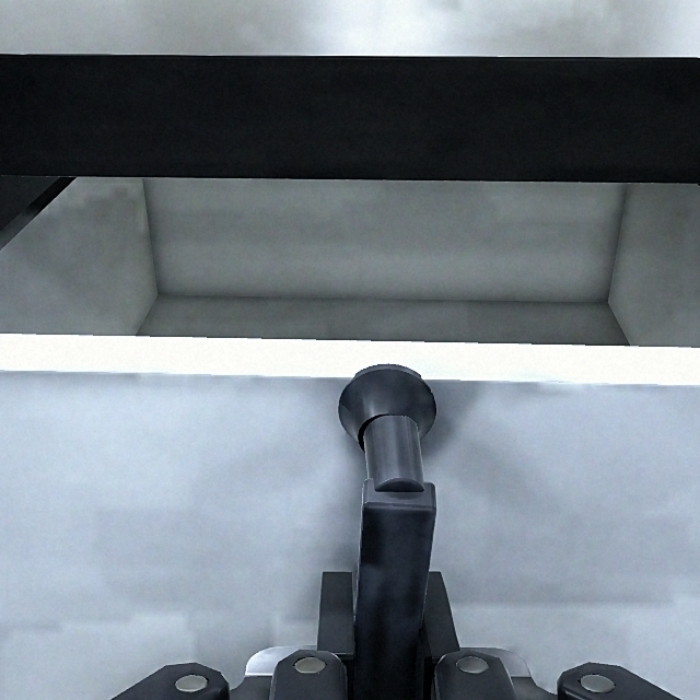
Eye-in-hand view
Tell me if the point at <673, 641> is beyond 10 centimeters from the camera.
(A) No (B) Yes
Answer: (B)
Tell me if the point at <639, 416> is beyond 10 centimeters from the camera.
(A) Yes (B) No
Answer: (A)
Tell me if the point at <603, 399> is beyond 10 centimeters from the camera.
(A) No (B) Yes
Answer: (B)
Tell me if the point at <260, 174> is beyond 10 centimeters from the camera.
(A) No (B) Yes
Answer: (B)
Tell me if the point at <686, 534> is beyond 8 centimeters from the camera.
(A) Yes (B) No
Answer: (A)
